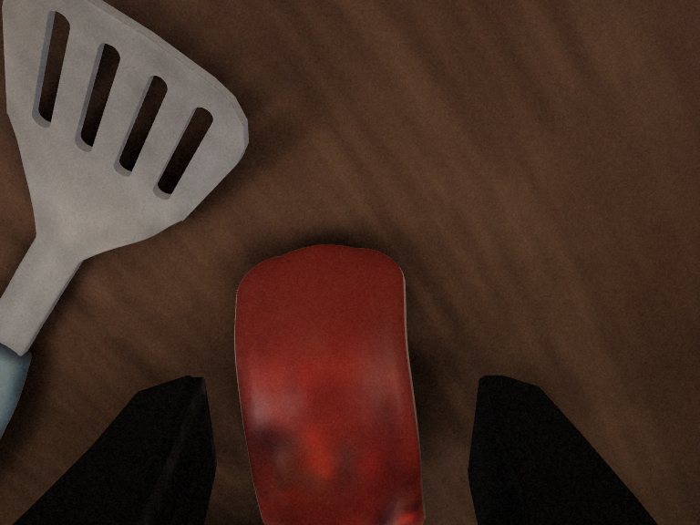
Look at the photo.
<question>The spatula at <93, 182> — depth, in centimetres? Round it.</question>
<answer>Depth: 9 centimetres.</answer>
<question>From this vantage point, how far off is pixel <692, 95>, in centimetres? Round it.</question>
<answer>9 centimetres or so.</answer>
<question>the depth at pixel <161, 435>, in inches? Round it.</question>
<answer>Its depth is about 3 inches.</answer>
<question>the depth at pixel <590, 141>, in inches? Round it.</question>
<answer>It's 4 inches away.</answer>
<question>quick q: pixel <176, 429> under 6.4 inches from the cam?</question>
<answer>Yes.</answer>
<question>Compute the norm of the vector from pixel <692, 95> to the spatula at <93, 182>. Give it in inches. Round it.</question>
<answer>It comes to 4 inches.</answer>
